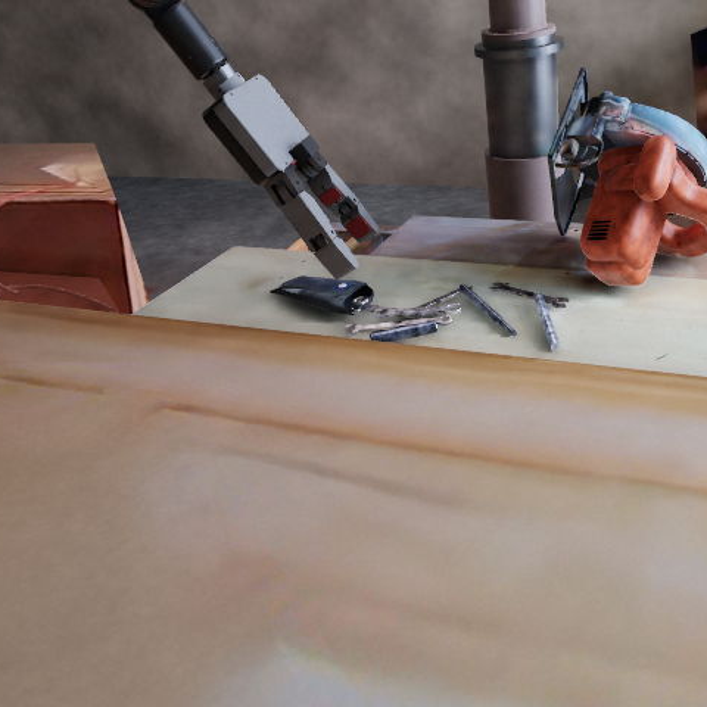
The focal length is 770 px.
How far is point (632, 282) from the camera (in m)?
1.066
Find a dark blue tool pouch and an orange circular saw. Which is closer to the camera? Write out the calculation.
Dark blue tool pouch: at (338, 292), depth ≈ 111.6 cm
Orange circular saw: at (654, 164), depth ≈ 95.5 cm
Compare the depths: 95.5 < 111.6
Closer to the camera: orange circular saw
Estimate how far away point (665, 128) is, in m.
1.009
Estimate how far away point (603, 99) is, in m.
1.024
